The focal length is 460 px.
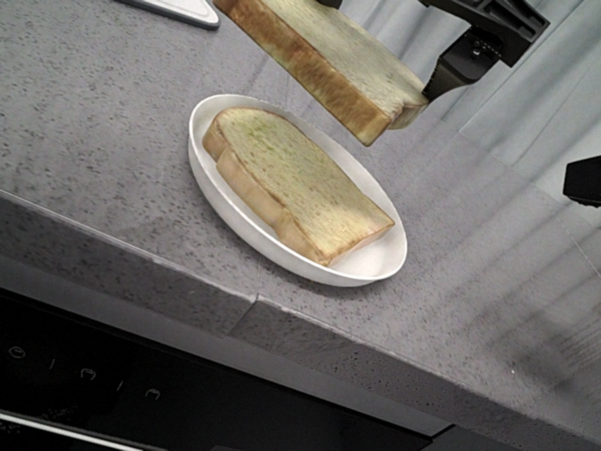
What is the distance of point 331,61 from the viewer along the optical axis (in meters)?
0.224

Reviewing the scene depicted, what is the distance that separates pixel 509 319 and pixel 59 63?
1.328ft

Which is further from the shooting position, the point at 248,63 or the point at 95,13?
the point at 248,63

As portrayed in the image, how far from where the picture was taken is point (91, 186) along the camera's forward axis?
0.760ft

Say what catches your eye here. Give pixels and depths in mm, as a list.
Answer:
- bread slice (317, 43): 232 mm

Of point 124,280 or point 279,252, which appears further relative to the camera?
point 279,252

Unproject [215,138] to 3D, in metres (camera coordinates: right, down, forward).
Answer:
(-0.056, -0.057, 0.300)

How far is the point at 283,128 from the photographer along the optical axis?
14.12 inches

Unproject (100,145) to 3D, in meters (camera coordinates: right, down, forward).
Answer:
(-0.113, -0.045, 0.257)

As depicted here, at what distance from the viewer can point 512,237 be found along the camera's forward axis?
58.7 centimetres

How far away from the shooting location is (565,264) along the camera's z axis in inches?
25.38

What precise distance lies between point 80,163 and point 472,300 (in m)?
0.319

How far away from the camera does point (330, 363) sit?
0.283 m

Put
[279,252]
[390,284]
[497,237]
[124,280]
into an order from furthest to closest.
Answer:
1. [497,237]
2. [390,284]
3. [279,252]
4. [124,280]

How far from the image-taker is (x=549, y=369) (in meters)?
0.386

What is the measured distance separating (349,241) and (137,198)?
13.2cm

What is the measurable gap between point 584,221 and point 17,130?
1039mm

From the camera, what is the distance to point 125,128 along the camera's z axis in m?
0.281
